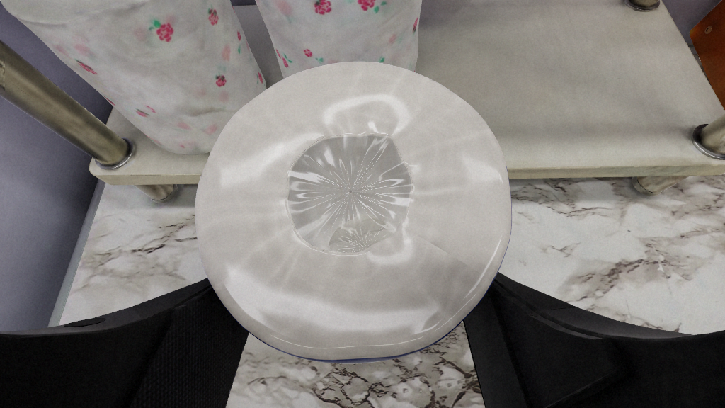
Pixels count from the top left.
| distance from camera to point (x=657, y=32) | 11.2 inches. |
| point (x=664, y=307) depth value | 10.2 inches. |
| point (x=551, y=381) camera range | 2.8 inches. |
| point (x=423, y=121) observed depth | 4.4 inches. |
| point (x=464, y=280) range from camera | 3.6 inches. |
